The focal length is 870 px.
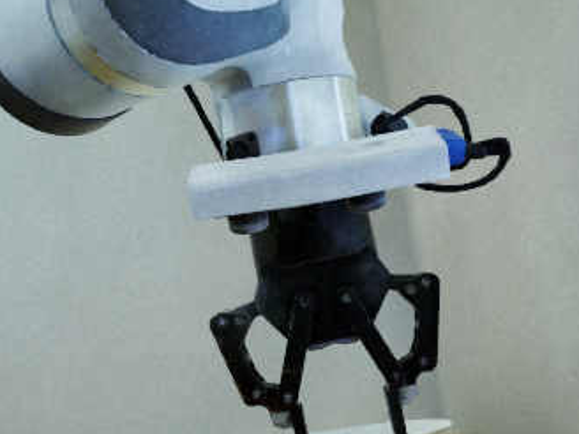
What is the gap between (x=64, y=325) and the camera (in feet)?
4.314

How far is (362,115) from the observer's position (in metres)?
0.514

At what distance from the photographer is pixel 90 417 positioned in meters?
1.291

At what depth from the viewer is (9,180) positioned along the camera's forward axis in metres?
1.353

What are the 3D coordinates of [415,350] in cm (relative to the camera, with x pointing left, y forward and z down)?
(-7.6, 51.0, 8.0)

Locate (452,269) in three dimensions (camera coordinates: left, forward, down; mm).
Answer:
(-217, 1133, 69)

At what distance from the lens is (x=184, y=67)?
0.440 m

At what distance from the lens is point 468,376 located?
3.683 ft

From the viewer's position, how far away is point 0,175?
1.354m

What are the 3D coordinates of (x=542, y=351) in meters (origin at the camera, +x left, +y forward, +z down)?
(-0.251, 0.835, 0.134)

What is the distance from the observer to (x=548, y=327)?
2.666ft

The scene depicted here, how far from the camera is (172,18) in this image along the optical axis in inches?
16.55
